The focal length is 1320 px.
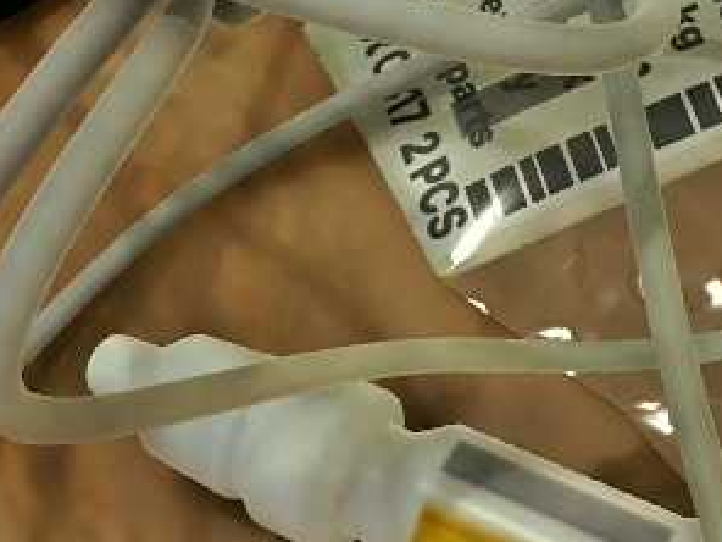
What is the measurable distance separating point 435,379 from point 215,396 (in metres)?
0.07

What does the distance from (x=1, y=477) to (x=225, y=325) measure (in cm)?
3.5

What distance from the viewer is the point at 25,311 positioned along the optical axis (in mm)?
81

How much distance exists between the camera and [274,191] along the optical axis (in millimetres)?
188

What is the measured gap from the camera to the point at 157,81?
8.7 centimetres

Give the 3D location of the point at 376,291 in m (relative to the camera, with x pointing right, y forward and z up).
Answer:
(0.002, 0.179, -0.003)

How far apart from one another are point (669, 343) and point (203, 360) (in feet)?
0.21

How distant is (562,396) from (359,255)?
34 millimetres

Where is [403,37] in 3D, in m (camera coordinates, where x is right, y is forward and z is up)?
(0.003, 0.089, 0.016)

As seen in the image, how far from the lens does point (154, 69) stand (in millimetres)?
88

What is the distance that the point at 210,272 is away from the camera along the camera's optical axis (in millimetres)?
184

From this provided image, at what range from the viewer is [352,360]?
4.50 inches

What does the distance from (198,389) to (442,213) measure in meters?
0.08

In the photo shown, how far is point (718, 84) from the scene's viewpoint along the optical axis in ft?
0.59

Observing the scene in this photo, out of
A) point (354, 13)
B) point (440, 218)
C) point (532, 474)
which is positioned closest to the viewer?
point (354, 13)

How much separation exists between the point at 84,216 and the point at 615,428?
99 millimetres

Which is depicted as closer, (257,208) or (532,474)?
(532,474)

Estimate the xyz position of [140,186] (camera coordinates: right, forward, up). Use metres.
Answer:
(-0.031, 0.192, 0.012)

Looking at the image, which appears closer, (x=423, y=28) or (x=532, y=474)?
(x=423, y=28)

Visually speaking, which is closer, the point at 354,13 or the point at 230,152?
the point at 354,13

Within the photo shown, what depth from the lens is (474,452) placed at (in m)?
0.15

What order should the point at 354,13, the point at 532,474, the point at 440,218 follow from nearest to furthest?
the point at 354,13, the point at 532,474, the point at 440,218

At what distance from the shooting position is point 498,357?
12.8 centimetres
